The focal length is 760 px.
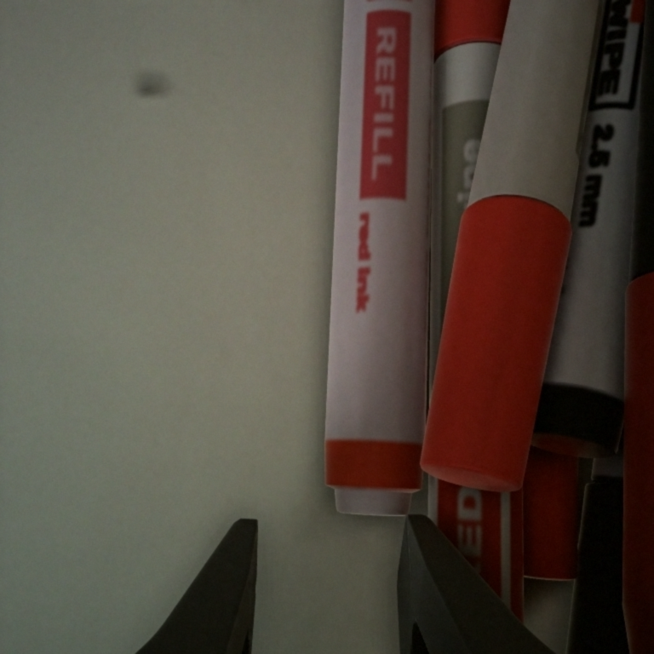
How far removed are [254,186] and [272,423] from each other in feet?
0.140

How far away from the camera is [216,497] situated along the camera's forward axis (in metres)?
0.124

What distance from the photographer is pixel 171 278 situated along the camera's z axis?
0.431ft

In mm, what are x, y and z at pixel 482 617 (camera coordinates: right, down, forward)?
(16, 30, 79)

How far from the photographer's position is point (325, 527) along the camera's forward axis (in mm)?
124

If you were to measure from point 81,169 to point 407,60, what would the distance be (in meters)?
0.060

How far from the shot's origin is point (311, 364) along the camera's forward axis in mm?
129

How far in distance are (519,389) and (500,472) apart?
1.1cm

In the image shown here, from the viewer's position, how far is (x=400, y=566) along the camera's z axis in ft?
0.367

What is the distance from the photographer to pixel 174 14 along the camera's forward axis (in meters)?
0.142

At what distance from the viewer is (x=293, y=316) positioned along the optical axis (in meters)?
0.131

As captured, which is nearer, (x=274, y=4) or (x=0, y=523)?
(x=0, y=523)

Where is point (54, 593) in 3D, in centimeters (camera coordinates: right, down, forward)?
(-4.3, 4.2, 12.0)

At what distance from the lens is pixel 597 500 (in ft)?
0.385

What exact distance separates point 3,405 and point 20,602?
0.031 metres

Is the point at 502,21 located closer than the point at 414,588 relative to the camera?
No

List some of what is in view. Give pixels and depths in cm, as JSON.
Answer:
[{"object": "white marker", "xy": [354, 446], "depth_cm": 11.2}]
